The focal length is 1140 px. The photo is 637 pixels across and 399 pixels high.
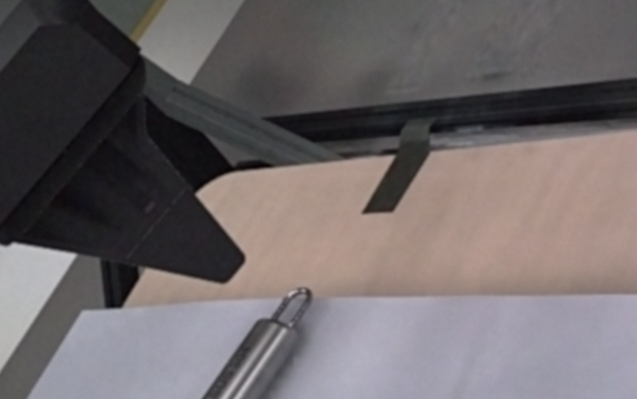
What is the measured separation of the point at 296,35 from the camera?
2.208 m

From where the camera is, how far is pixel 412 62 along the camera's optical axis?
189.9 cm

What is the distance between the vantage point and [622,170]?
1.500ft

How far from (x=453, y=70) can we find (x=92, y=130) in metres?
1.559

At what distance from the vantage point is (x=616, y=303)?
38.4 cm

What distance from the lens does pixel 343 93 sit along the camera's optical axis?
195.6 cm

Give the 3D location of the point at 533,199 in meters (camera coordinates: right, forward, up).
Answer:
(0.091, 0.476, 0.000)

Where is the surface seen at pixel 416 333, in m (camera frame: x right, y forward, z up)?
(0.037, 0.430, -0.051)

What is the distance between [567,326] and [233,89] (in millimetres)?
1846

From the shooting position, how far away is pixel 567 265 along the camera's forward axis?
1.437 feet

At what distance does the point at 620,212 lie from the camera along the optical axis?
0.442 meters

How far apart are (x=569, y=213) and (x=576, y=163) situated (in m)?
0.029

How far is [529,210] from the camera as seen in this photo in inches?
18.60

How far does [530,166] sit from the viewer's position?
49.2 centimetres

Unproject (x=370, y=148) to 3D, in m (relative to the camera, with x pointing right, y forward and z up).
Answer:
(0.083, 1.794, 0.080)

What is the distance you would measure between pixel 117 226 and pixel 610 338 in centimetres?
16.8

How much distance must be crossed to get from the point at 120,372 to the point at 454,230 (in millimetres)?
166

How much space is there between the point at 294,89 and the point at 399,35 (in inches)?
8.50
